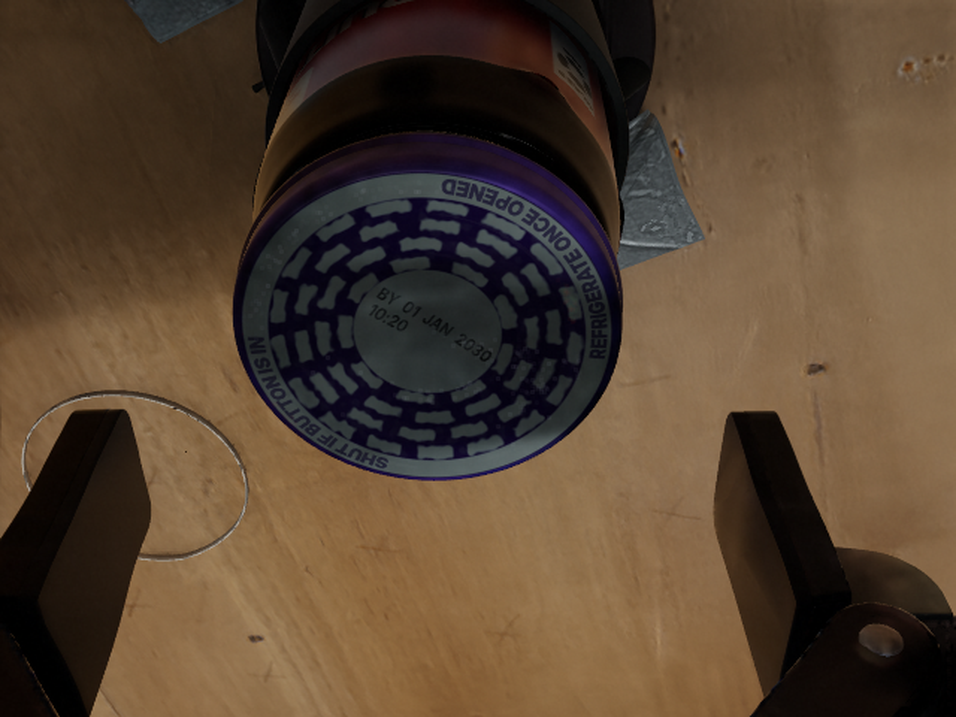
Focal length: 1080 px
the rubber band along-axis distance ahead of gripper (millimeters): 153
fingers closest to point x=820, y=94 or point x=408, y=153: point x=408, y=153
point x=852, y=531 separation from fingertips (millimeters): 274
the rubber band horizontal side vs hand: left
